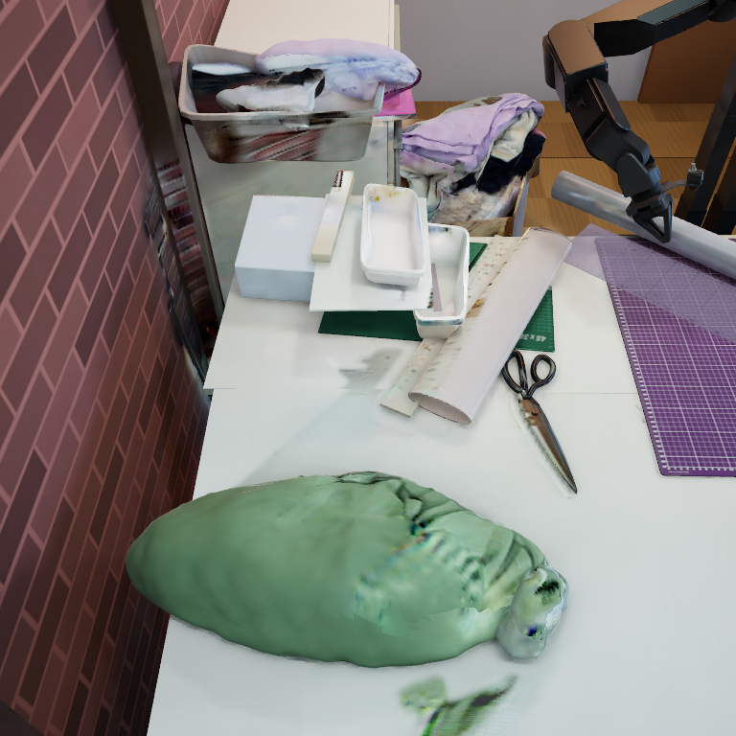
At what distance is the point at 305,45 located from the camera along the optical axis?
1726 millimetres

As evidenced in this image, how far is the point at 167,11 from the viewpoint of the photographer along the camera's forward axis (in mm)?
1815

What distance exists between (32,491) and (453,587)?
672 mm

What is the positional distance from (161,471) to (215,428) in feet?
2.025

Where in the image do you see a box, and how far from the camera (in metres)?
(279,260), 1.409 metres

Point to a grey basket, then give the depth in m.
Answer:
(266,136), 1.668 m

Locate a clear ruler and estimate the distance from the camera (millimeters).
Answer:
(660,270), 1492 millimeters

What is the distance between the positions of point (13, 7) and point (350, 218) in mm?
674

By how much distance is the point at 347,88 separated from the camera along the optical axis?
1747 millimetres

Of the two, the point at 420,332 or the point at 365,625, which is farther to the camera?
the point at 420,332

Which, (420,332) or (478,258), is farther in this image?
(478,258)

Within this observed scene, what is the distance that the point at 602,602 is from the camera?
1036 millimetres

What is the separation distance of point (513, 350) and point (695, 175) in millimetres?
459

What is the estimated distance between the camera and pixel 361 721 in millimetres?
937

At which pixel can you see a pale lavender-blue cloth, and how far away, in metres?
(350,70), 1.710 metres

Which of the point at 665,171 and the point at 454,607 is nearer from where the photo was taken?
the point at 454,607

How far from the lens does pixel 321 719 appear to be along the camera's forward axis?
3.082 feet

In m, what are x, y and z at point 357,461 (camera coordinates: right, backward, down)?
(-0.017, -1.201, 0.154)

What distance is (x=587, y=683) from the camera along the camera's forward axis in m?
0.963

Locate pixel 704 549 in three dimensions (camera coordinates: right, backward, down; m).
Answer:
(0.501, -1.087, 0.270)

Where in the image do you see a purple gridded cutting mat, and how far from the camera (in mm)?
[676,401], 1269 mm

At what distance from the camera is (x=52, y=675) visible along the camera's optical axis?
3.993 feet
